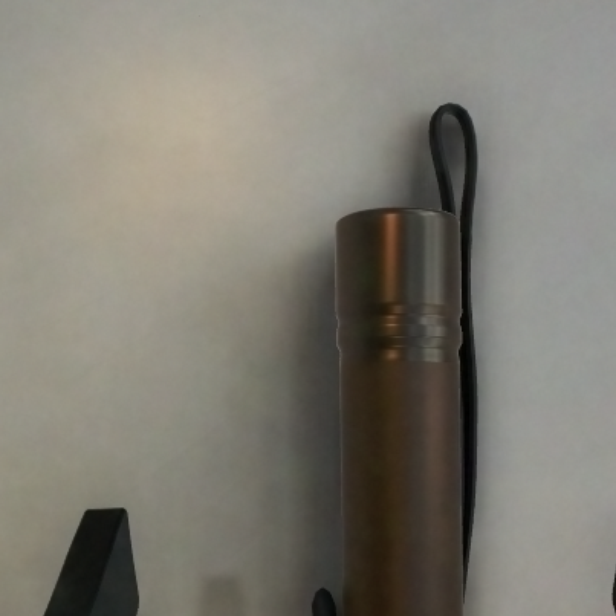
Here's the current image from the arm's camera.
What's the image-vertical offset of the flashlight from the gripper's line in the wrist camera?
up by 0.4 cm
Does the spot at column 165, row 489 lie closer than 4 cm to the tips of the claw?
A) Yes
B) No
B) No
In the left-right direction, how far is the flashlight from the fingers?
right by 0.4 cm
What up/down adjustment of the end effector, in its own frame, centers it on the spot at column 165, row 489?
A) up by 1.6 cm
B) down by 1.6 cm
B) down by 1.6 cm
